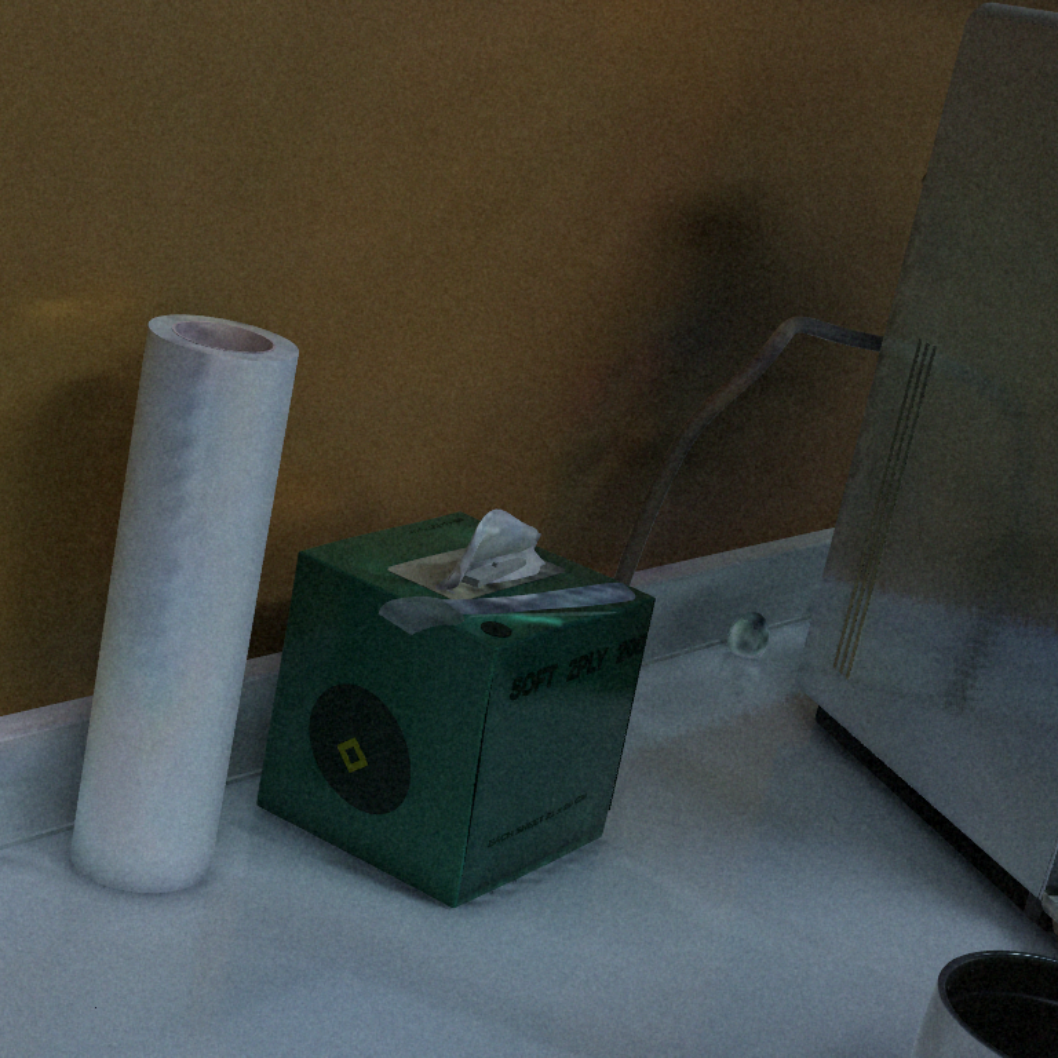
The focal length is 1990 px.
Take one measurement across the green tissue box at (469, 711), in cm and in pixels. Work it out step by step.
Physical size ≈ 15.6 cm
Edges: (278, 671), (623, 745)
Size in pixels = √((623 − 278)² + (745 − 671)²) = 353 px
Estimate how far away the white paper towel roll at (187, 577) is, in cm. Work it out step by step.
Physical size ≈ 22.1 cm
Edges: (140, 892), (226, 319)
Size in pixels = √((226 − 140)² + (892 − 319)²) = 579 px
Distance from the camera = focal length × physical size ÷ size in pixels = 1990 × 22.1 ÷ 579 = 76.0 cm
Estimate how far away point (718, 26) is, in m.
1.006
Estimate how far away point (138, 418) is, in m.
0.727
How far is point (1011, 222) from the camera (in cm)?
91.9
